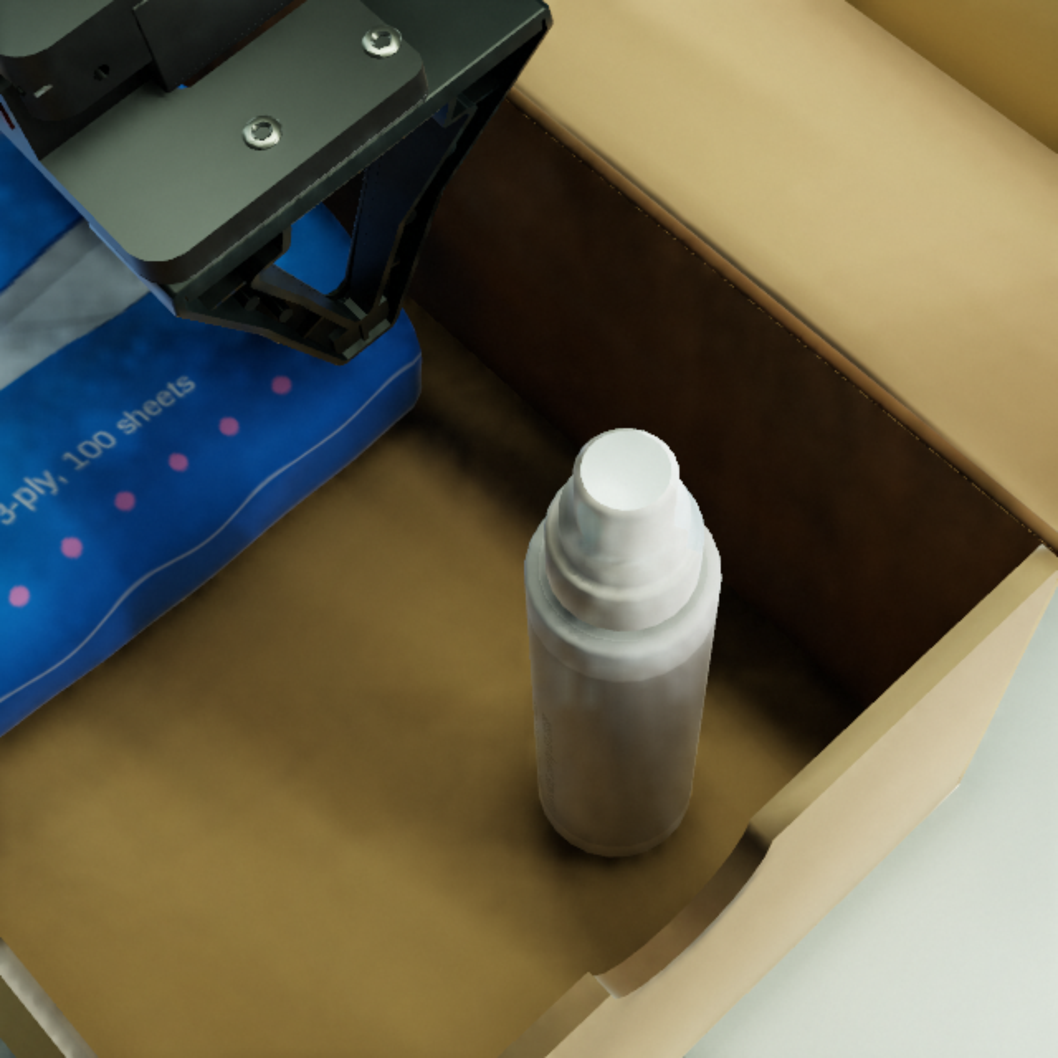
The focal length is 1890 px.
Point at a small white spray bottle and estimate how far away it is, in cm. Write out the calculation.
Position in the image: (622, 653)
Edges: (529, 642), (712, 642)
Size in the image = 712 − 529 = 183 px
Actual size ≈ 2.6 cm
Depth = focal length × actual size / size in the image = 1890 × 2.6 / 183 = 26.9 cm
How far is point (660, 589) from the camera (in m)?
0.248
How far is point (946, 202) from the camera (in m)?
0.345
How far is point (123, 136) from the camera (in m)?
0.248
